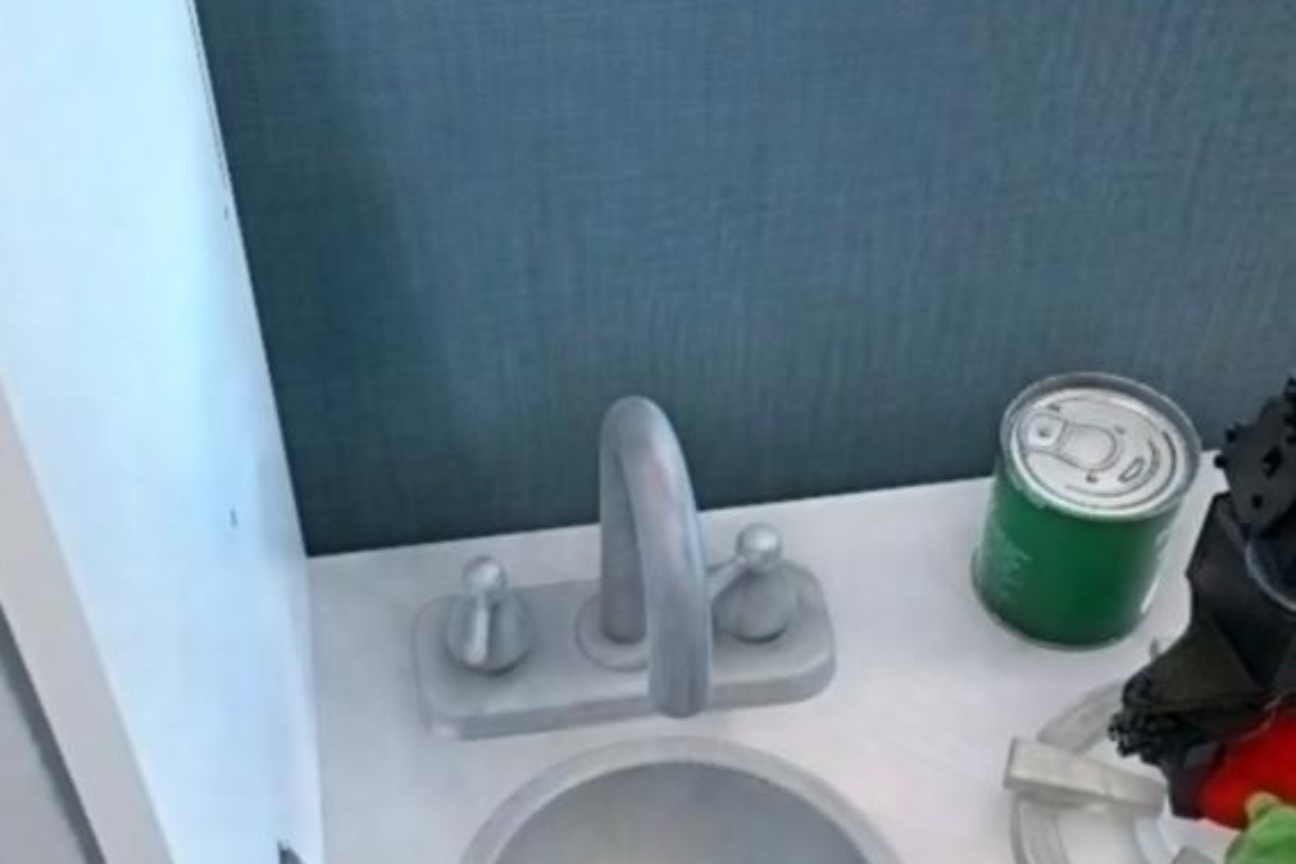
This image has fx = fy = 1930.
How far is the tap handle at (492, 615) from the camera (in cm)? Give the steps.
Actual size ≈ 2.6 cm
Opposite edges: (453, 615), (525, 615)
Apparent size = 525 - 453 = 72 px
Depth = focal length × actual size / apparent size = 1930 × 2.6 / 72 = 69.7 cm
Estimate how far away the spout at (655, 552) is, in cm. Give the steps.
Actual size ≈ 9.4 cm
Opposite edges: (655, 404), (655, 708)
Apparent size = 708 - 404 = 304 px
Depth = focal length × actual size / apparent size = 1930 × 9.4 / 304 = 59.7 cm
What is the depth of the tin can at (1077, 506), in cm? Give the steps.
Actual size ≈ 10.4 cm
Opposite edges: (1029, 643), (1124, 377)
Apparent size = √((1124 - 1029)² + (643 - 377)²) = 282 px
Depth = focal length × actual size / apparent size = 1930 × 10.4 / 282 = 71.2 cm
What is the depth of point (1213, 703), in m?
0.568
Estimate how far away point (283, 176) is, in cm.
66.2
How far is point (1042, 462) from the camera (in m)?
0.681
